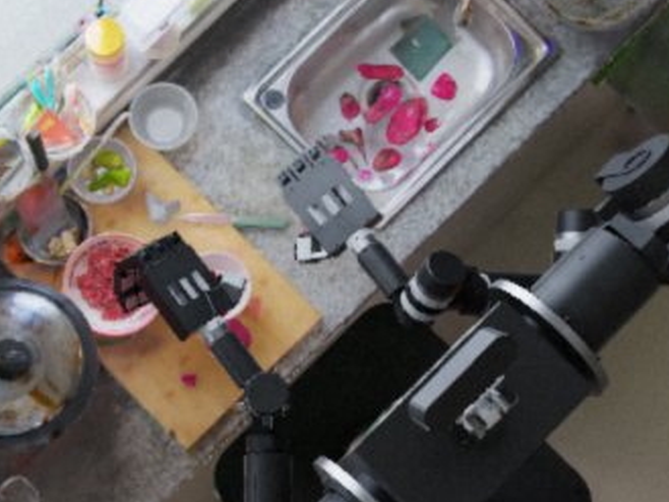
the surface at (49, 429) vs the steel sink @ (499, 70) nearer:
The surface at (49, 429)
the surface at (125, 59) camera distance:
10.4 feet
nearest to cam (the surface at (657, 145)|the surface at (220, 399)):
The surface at (657, 145)
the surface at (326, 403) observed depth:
12.0 feet
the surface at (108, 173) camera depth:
10.7 feet
